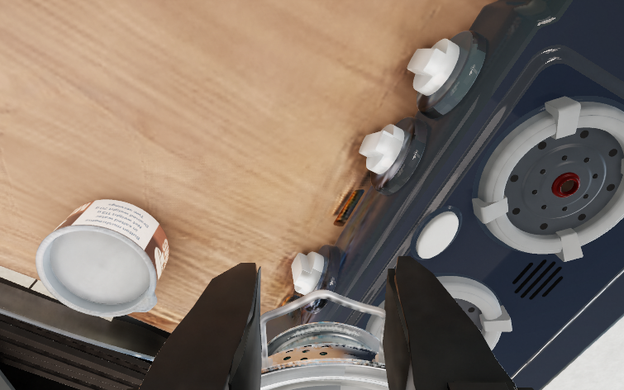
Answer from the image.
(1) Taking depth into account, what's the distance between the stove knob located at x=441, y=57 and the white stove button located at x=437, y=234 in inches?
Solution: 3.4 inches
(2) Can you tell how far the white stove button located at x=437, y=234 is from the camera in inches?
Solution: 8.0 inches
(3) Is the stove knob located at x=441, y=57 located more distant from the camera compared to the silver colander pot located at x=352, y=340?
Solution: yes
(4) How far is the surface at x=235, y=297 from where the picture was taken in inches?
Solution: 3.6 inches
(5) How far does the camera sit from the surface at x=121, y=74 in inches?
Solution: 8.3 inches
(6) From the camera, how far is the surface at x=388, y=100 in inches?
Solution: 8.7 inches
